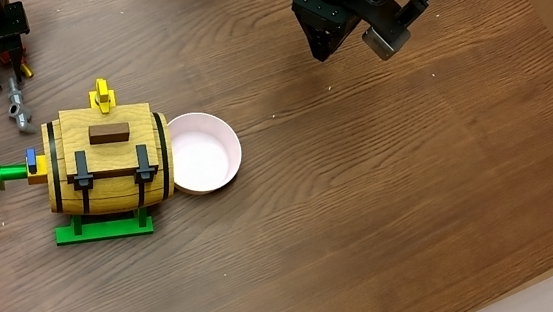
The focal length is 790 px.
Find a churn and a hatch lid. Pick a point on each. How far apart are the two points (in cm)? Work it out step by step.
Churn: pixel (73, 195), depth ≈ 95.2 cm
Hatch lid: pixel (128, 144), depth ≈ 94.0 cm
Offset in the image plane ≈ 9.2 cm
Depth offset = 95.2 − 94.0 = 1.2 cm
Total distance = √(offset in the image plane² + depth offset²) = √(9.2² + 1.2²) = 9.3 cm
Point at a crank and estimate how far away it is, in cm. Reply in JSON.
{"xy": [6, 171], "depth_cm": 97.4}
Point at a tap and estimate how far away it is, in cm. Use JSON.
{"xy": [24, 114], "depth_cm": 111.4}
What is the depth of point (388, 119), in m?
1.234
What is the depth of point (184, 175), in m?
1.142
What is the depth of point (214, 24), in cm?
124.2
